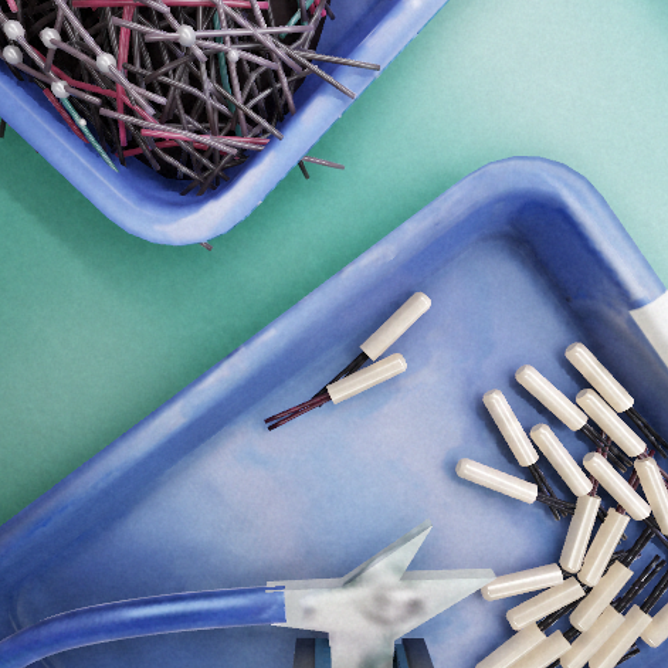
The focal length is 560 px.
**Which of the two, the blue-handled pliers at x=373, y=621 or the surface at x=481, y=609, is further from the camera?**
The farther one is the surface at x=481, y=609.

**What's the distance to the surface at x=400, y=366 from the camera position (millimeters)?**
156 mm, roughly.

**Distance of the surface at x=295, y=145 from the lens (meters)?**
I'd estimate 0.136 m.

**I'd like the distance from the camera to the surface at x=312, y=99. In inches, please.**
5.4 in from the camera.

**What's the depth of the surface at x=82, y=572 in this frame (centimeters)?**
16.3 cm or so.

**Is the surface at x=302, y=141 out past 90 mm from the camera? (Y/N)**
Y

